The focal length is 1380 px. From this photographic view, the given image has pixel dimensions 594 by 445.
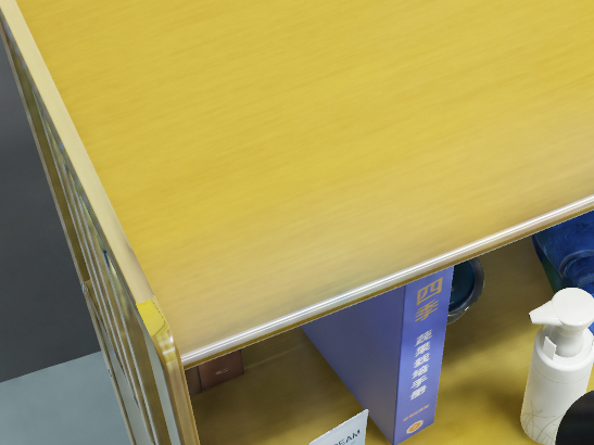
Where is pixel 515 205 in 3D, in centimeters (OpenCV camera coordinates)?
(13.1, -1.0, 84.4)

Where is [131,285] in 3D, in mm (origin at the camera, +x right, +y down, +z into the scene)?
(-96, 37, 799)

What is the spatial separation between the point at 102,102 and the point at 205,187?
101 millimetres

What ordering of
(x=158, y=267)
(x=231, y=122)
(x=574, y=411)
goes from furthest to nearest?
(x=231, y=122) → (x=158, y=267) → (x=574, y=411)

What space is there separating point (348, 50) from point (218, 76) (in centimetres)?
8.8

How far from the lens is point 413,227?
0.837 meters

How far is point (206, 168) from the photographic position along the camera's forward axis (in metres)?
0.869

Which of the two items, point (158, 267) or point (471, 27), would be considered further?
point (471, 27)

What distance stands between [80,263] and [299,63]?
401 millimetres

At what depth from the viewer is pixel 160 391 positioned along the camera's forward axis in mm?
856

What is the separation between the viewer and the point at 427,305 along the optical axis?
1001 millimetres

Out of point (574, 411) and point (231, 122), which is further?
point (231, 122)

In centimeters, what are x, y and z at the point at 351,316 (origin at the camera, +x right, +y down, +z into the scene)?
(4.3, 7.4, 109.7)

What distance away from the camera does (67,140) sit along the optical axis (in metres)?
0.866

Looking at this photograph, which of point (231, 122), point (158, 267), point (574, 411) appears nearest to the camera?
point (574, 411)

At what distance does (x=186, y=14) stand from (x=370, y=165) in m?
0.182

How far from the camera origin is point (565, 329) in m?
1.029

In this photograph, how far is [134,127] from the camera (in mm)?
891

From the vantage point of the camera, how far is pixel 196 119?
89.3 cm

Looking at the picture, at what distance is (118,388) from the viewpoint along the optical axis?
56.03 inches

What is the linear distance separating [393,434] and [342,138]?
359mm

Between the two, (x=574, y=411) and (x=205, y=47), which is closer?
(x=574, y=411)

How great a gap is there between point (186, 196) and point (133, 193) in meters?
0.034
